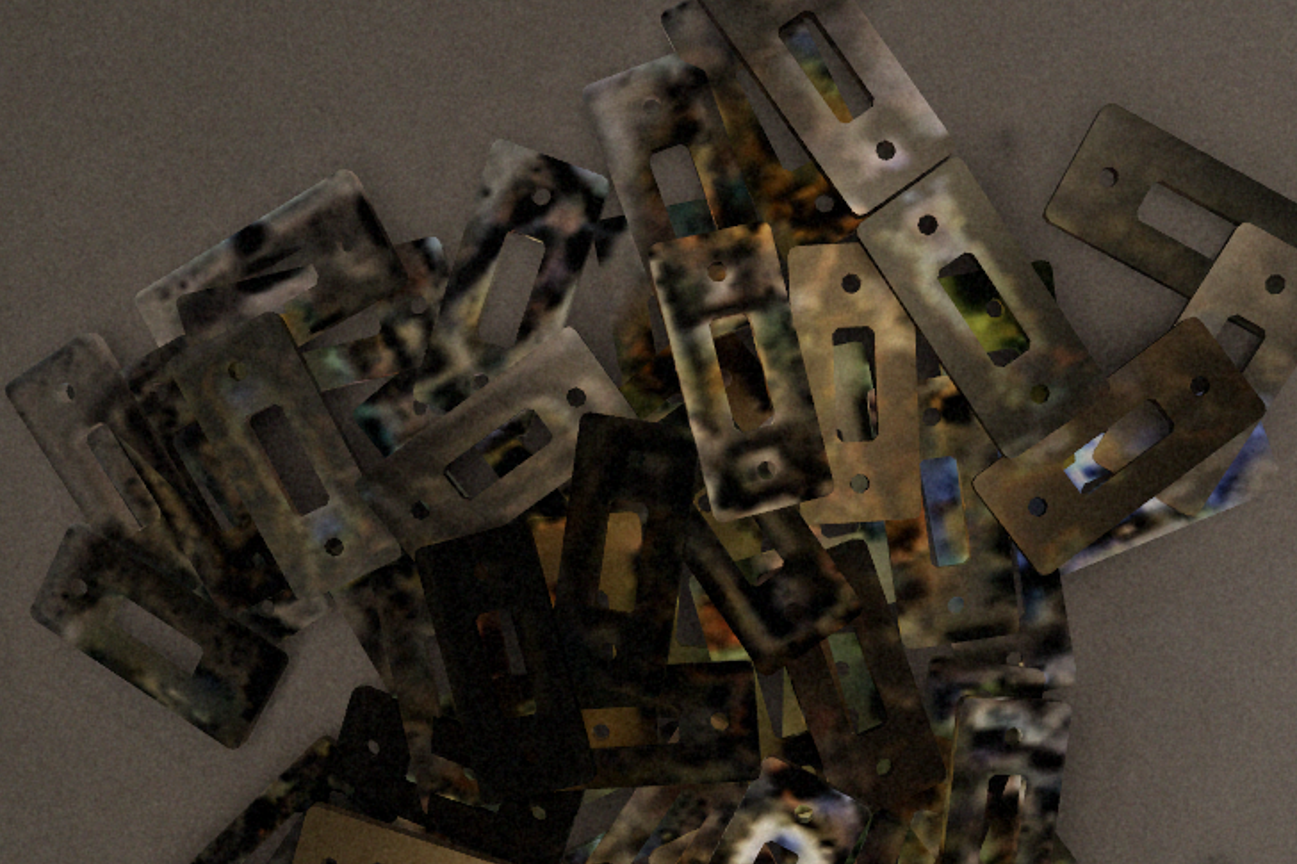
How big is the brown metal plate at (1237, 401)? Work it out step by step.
Real size: about 4.6 cm
Edges: (1004, 531), (1231, 361)
Apparent size = sqrt((1231 - 1004)^2 + (531 - 361)^2) = 284 px
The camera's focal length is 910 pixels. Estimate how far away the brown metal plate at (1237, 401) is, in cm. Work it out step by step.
Distance = focal length * real size / apparent size = 910 * 4.6 / 284 = 14.7 cm
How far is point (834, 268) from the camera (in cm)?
15.0
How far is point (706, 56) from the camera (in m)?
0.150
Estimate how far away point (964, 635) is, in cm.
15.9
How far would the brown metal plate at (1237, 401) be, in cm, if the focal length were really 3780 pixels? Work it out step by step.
Distance = focal length * real size / apparent size = 3780 * 4.6 / 284 = 61.2 cm
